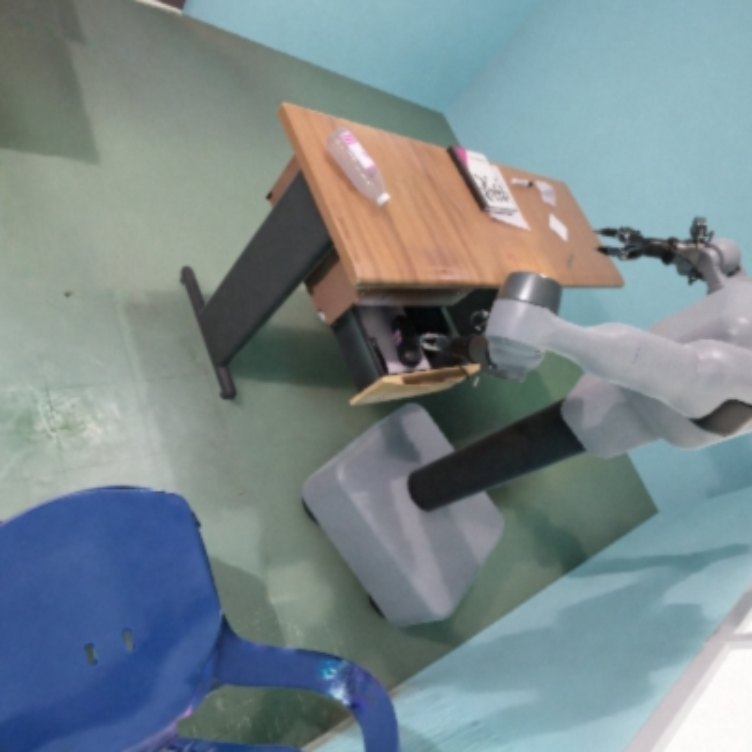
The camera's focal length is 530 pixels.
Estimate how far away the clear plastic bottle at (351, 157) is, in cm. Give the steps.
True size ≈ 17.8 cm
Endpoints: (332, 131), (380, 196)
Apparent size = √((380 − 332)² + (196 − 131)²) = 81 px
Depth = focal length × true size ÷ apparent size = 530 × 17.8 ÷ 81 = 116.5 cm
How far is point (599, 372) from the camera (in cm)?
78.2
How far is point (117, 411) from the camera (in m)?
1.42
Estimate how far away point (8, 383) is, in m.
1.29
